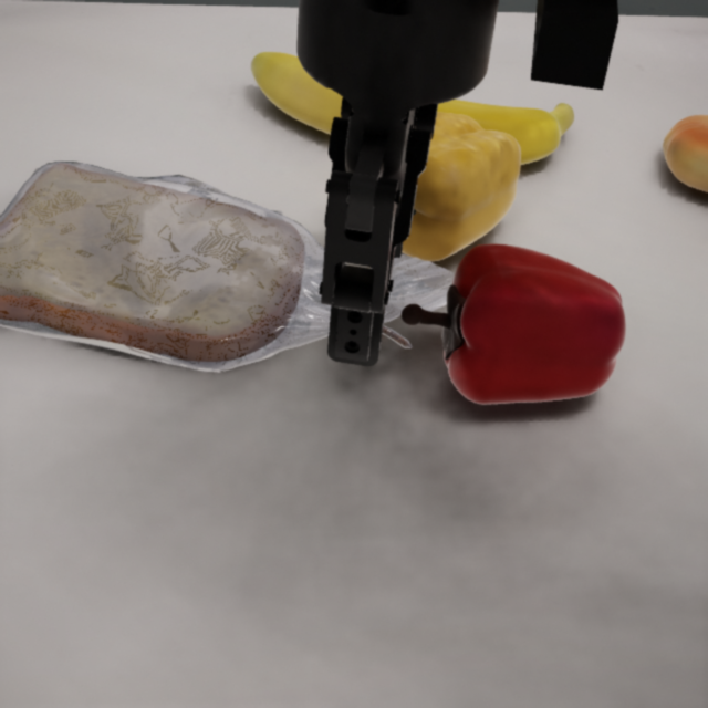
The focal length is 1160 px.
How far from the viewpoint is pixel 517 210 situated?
2.098ft

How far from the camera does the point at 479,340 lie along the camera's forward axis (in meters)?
0.48

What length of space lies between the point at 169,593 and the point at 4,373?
143 mm

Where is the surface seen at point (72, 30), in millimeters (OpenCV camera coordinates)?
(-188, -216, 774)

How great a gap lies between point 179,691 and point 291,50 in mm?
505

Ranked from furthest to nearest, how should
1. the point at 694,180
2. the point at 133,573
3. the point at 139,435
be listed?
the point at 694,180, the point at 139,435, the point at 133,573

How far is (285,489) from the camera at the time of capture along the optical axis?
1.509ft

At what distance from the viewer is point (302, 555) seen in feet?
1.42

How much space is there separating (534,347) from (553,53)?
12.9cm

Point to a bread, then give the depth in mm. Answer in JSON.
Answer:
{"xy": [201, 245], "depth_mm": 552}

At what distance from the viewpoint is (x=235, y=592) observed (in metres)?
0.42

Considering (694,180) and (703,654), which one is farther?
(694,180)

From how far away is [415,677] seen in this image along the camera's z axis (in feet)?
1.30

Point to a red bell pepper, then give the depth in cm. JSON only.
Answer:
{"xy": [496, 341], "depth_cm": 47.5}

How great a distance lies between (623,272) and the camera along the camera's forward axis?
60.0 centimetres

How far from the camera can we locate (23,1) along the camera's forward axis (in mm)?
804

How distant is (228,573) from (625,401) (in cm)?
20.2

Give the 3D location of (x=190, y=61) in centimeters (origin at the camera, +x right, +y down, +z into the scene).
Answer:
(-10.6, -19.0, 75.2)

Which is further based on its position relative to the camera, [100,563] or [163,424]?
[163,424]
